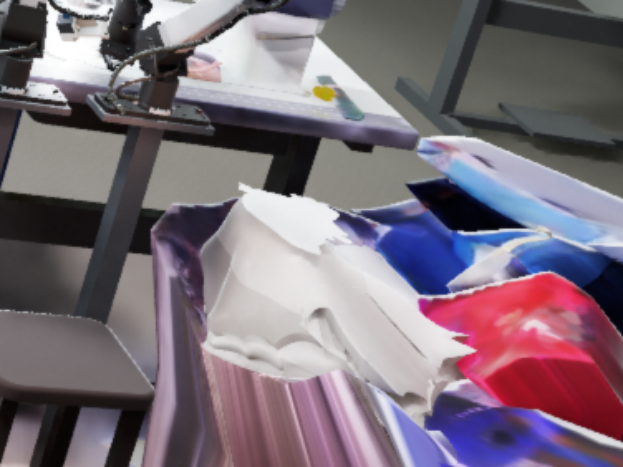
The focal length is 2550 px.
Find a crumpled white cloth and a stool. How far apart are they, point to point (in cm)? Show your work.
Crumpled white cloth: at (378, 338), depth ≈ 428.8 cm
Stool: at (47, 361), depth ≈ 405.2 cm
Offset across the image ≈ 52.5 cm
Depth offset = 428.8 − 405.2 = 23.6 cm
Straight-line distance = √(offset across the image² + depth offset²) = √(52.5² + 23.6²) = 57.6 cm
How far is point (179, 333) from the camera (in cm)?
446.8
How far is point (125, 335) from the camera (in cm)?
536.4
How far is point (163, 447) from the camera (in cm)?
457.6
